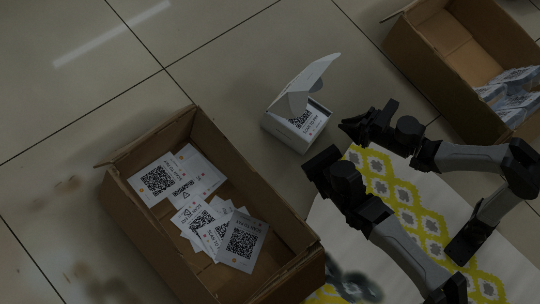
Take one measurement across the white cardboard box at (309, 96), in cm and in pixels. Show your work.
Physical size ≈ 15.5 cm
Edges: (290, 81), (331, 113)
Size in the image = √((331 - 290)² + (113 - 81)²) = 52 px
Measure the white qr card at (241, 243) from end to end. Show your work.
Physical size ≈ 14.8 cm
Edges: (232, 267), (252, 217)
Size in the image = √((252 - 232)² + (267 - 217)²) = 54 px
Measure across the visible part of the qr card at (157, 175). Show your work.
Physical size ≈ 10.2 cm
Edges: (149, 164), (170, 194)
Size in the image = √((170 - 149)² + (194 - 164)²) = 37 px
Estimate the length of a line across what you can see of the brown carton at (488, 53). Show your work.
Physical size ≈ 35.6 cm
Edges: (433, 102), (520, 25)
Size in the image = √((520 - 433)² + (102 - 25)²) = 116 px
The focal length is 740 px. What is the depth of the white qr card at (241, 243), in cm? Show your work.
Depth = focal length · physical size / size in the image = 740 · 14.8 / 54 = 202.8 cm
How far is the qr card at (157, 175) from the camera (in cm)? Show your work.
Depth = focal length · physical size / size in the image = 740 · 10.2 / 37 = 204.0 cm
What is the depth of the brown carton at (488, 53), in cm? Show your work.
Depth = focal length · physical size / size in the image = 740 · 35.6 / 116 = 227.1 cm
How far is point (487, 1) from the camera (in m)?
2.26
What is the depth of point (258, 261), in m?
1.93
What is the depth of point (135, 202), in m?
1.76
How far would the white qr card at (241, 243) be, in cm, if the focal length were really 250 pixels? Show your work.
Depth = focal length · physical size / size in the image = 250 · 14.8 / 54 = 68.5 cm
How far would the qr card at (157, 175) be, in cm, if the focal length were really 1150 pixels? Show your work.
Depth = focal length · physical size / size in the image = 1150 · 10.2 / 37 = 317.0 cm
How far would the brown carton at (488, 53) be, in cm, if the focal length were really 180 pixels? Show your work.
Depth = focal length · physical size / size in the image = 180 · 35.6 / 116 = 55.2 cm
